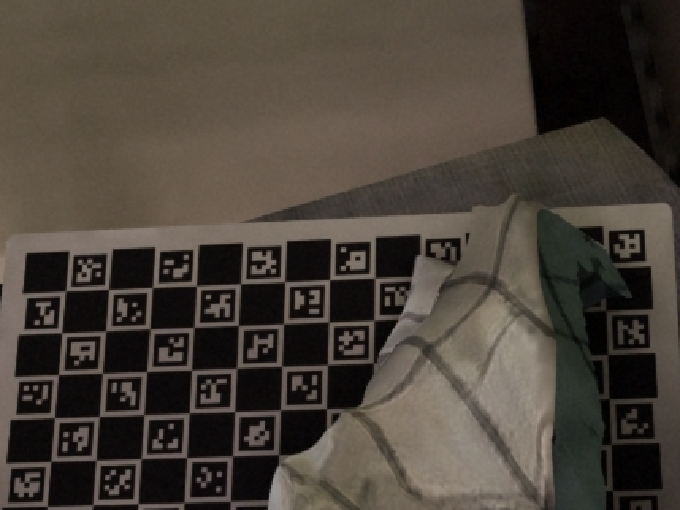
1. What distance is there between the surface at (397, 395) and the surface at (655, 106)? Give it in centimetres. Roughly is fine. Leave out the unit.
122
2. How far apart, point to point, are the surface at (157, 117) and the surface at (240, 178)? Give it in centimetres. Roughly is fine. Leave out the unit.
6
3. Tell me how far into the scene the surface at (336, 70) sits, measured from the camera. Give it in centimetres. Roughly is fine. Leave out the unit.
105
